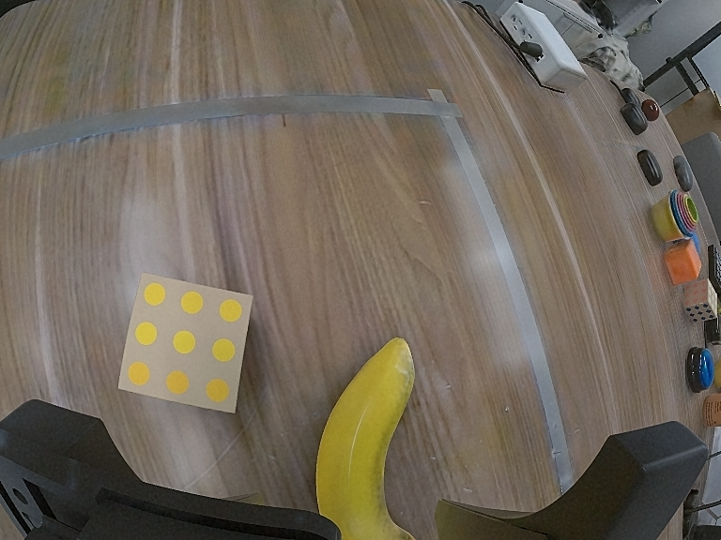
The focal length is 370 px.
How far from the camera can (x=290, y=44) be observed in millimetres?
293

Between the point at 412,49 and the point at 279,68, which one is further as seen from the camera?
the point at 412,49

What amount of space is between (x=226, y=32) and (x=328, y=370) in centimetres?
30.1

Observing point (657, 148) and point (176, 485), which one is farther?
point (657, 148)

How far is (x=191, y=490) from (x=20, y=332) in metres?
0.147

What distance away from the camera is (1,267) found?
0.541 feet

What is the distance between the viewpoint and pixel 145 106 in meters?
0.231

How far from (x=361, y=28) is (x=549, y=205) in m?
0.270

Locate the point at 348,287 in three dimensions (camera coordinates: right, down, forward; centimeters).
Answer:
(-0.8, 1.2, 24.7)

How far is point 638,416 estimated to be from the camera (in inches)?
12.68

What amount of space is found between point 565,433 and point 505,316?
0.129m

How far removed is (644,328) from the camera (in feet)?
1.190

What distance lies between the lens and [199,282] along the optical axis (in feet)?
0.703

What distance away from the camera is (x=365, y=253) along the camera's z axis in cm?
25.8

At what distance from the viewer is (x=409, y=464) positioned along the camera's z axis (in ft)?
0.741

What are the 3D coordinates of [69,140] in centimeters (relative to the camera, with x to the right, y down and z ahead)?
(-21.4, -9.6, 20.3)

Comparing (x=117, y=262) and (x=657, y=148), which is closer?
(x=117, y=262)

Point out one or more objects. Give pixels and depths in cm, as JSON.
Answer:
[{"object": "dark grey computer mouse", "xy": [684, 182], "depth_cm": 63.1}, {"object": "blue dome button", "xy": [700, 371], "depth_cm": 42.9}, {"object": "white box", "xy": [552, 70], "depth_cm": 39.2}, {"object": "orange cube", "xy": [684, 265], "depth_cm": 46.5}, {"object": "patterned cube", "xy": [182, 349], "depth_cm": 15.0}, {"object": "toy banana", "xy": [358, 470], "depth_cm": 18.1}]
